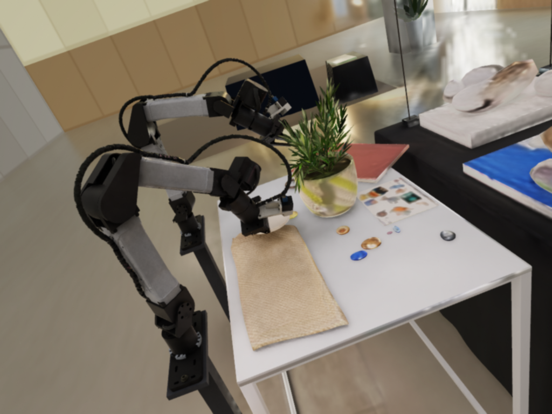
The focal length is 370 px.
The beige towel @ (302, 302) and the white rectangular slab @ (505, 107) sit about 1.08 metres from each other.
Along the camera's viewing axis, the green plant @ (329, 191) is 1.01 metres out.
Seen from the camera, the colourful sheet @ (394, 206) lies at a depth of 1.04 metres.
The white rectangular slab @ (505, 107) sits 1.33 metres from the camera.
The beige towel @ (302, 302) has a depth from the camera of 0.82 metres.
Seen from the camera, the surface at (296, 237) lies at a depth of 1.02 metres.
